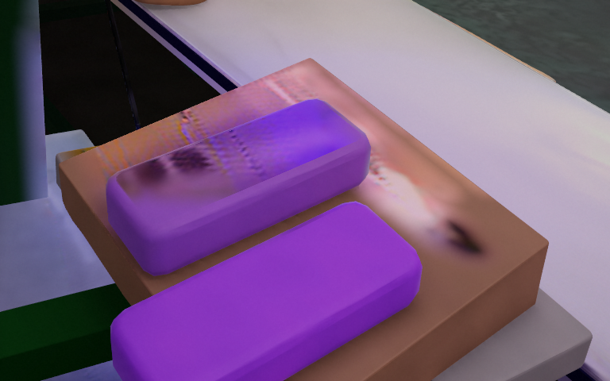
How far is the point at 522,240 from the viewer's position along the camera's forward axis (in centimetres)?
42.4

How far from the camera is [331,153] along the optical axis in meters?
0.43

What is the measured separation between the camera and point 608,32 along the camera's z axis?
1035 mm

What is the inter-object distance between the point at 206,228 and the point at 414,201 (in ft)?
0.34

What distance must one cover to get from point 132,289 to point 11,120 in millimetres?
358

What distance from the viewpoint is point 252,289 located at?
1.169 ft

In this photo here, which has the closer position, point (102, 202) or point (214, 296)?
point (214, 296)

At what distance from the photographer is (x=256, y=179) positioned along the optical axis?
1.355 feet

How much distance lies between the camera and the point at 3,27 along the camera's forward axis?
680mm

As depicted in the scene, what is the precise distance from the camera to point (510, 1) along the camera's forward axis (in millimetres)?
1084

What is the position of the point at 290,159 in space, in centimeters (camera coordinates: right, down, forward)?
(-0.6, -1.3, 42.7)

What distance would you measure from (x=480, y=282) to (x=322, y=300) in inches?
3.18

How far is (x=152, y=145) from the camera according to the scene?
1.560ft

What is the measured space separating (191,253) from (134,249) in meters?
0.02

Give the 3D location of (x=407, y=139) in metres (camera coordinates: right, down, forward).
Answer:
(0.052, -0.026, 0.491)

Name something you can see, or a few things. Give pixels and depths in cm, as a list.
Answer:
- purple block [233,328]: 33.9 cm
- dark cord [125,67]: 67.5 cm

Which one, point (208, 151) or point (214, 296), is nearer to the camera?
point (214, 296)

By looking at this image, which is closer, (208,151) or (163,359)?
(163,359)
